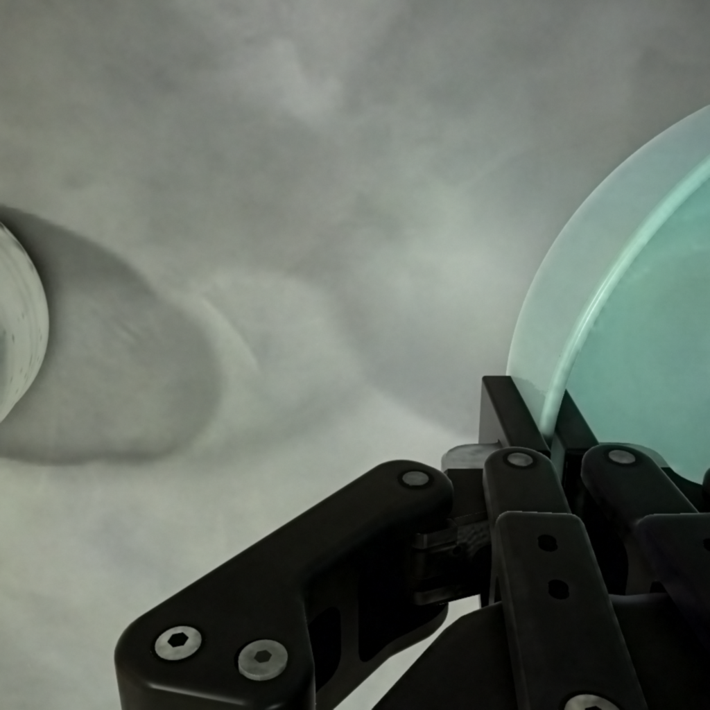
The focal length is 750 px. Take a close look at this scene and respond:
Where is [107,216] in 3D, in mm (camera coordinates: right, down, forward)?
(-74, -42, 225)

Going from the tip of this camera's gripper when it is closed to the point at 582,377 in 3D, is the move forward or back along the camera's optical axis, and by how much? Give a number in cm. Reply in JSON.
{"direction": "forward", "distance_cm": 4.1}

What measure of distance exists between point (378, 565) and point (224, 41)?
0.158 metres

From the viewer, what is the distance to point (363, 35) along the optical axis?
0.217 m

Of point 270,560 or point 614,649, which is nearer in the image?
point 614,649

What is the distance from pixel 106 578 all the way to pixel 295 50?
18.8 centimetres

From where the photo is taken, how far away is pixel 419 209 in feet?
0.774

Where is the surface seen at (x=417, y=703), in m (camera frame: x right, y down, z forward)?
(0.007, 0.038, 0.081)

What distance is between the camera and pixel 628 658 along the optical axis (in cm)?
7.8

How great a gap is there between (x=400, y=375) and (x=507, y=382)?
92 millimetres

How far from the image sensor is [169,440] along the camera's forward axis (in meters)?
0.251

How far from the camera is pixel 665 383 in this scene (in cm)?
22.2

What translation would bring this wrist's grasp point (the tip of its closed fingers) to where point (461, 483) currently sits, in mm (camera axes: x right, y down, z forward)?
(-19, 9, -41)

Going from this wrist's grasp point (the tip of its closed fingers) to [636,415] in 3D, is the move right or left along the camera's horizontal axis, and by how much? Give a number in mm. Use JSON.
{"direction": "right", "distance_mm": 46}

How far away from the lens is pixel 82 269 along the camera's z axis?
0.229m

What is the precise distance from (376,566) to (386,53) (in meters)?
0.154

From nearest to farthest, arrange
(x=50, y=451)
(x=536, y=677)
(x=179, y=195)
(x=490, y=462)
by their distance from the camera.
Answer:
(x=536, y=677)
(x=490, y=462)
(x=179, y=195)
(x=50, y=451)

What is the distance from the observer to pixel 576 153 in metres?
0.236

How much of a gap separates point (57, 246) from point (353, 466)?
121 mm

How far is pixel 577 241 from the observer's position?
0.496 ft

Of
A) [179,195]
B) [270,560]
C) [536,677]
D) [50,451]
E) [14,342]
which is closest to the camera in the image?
[536,677]

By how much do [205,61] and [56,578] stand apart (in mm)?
181

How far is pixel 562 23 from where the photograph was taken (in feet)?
0.731

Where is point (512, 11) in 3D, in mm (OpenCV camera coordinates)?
(46, -101, 220)

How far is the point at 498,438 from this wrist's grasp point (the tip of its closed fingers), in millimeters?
25

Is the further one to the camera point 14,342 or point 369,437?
point 369,437
